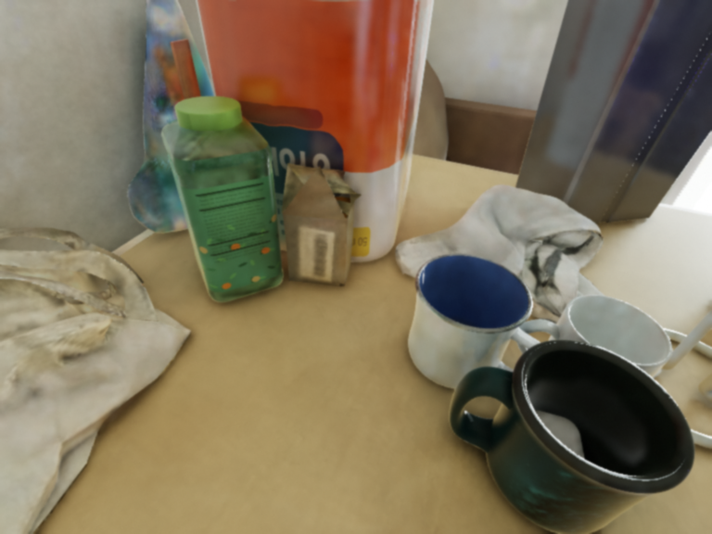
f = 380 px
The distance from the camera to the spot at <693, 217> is 619 mm.
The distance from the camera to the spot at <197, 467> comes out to 283 mm.
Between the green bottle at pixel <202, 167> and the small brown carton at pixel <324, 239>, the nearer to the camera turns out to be the green bottle.
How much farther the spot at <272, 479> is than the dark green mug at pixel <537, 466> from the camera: 45 mm.
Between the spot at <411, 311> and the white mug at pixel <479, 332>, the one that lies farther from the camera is the spot at <411, 311>.
